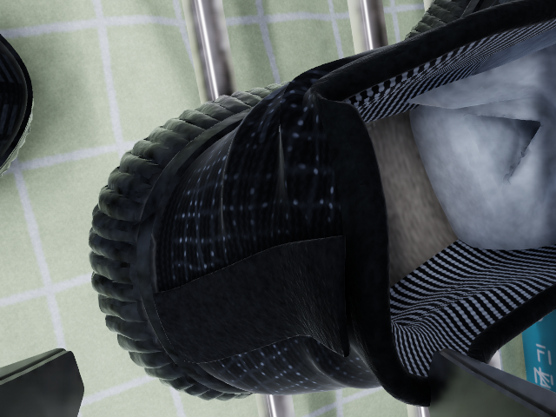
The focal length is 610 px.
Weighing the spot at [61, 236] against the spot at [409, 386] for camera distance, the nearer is the spot at [409, 386].
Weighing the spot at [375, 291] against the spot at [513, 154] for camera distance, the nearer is the spot at [375, 291].
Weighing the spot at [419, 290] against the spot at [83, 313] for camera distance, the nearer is the spot at [419, 290].
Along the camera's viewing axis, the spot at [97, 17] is 23 centimeters out.
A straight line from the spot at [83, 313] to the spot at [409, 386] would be 17 centimeters long.
